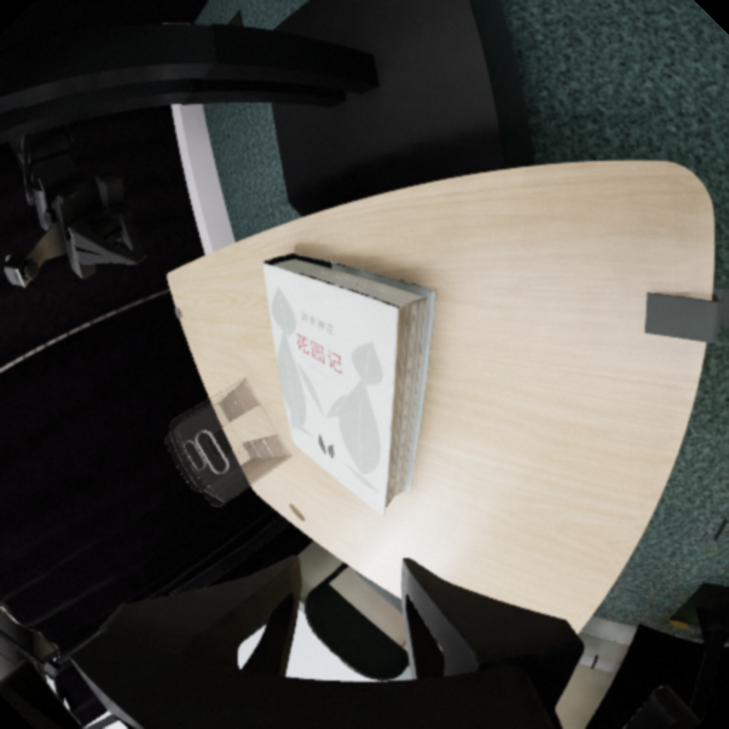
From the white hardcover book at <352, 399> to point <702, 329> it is twenty-three centimetres.
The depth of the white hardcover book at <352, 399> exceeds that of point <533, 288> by nine centimetres.
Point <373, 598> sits one hundred fifty-two centimetres from the camera.
